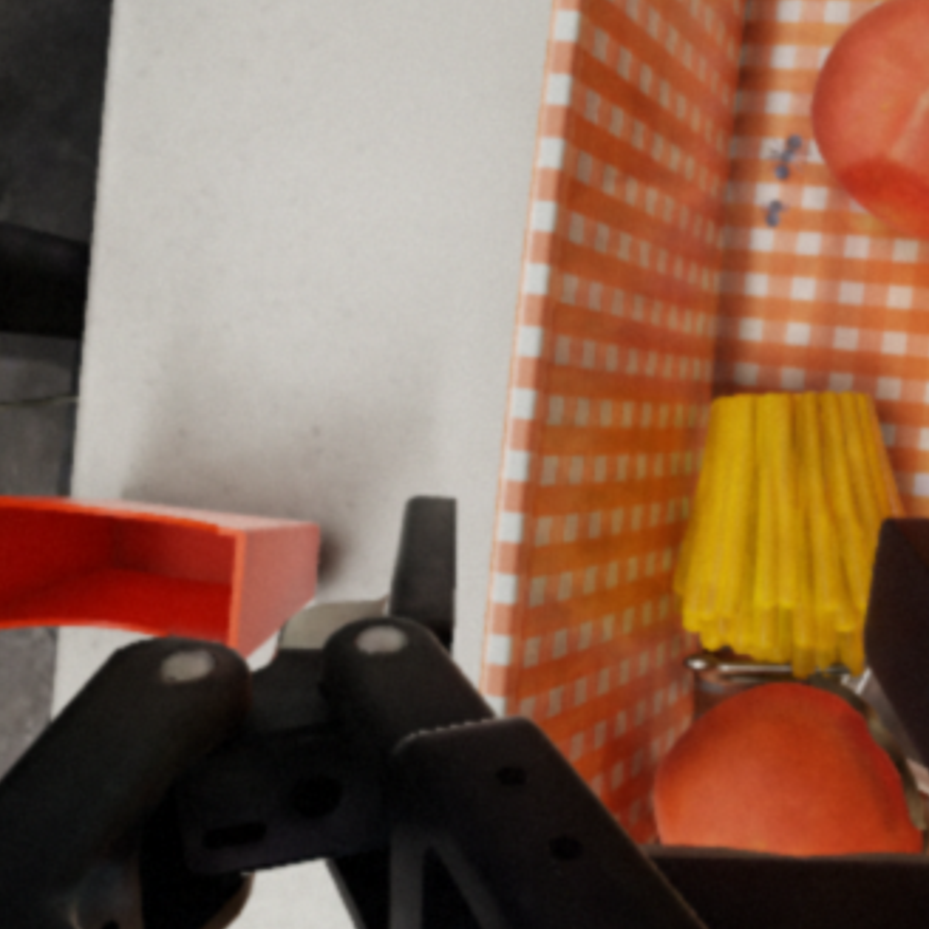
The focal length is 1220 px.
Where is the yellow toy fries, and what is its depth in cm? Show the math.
Location: (814, 485)
Opposite edges: (764, 659), (823, 394)
Size in pixels = sqrt((823 - 764)**2 + (659 - 394)**2) = 271 px
Real size ~ 6.0 cm
Depth = focal length * real size / size in pixels = 1220 * 6.0 / 271 = 27.0 cm
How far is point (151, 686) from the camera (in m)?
0.112
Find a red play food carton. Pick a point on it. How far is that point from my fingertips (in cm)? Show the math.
Where the fingertips would meet: at (657, 557), depth ~ 17.2 cm
Red play food carton: at (216, 556), depth ~ 32.8 cm
Ahead = object depth - fingertip depth = 32.8 - 17.2 = 15.6 cm
Right of the fingertips ~ -9.5 cm
Down from the fingertips ~ 1.4 cm
Straight-line distance = sqrt(ahead**2 + right**2 + down**2) = sqrt(15.6**2 + (-9.5)**2 + 1.4**2) = 18.3 cm
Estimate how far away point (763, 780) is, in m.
0.239
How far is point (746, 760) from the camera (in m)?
0.243
